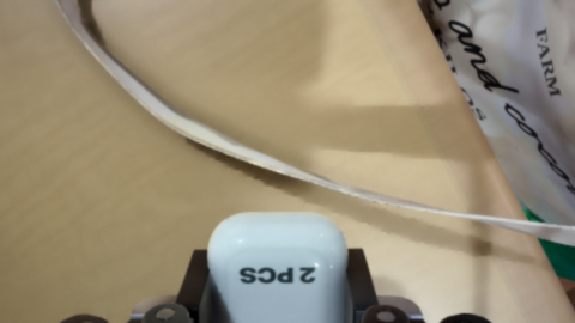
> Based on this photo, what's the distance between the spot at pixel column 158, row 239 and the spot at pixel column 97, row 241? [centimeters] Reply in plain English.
Around 3 cm, point to point.
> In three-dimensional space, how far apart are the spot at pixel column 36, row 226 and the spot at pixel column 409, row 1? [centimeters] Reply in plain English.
It's about 23 cm.
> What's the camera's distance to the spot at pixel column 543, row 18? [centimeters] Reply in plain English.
The camera is 28 cm from the spot at pixel column 543, row 18.
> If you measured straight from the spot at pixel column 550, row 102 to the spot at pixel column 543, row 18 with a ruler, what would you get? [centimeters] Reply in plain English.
Estimated: 5 cm.
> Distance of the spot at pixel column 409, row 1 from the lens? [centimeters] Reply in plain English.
About 28 cm from the camera.
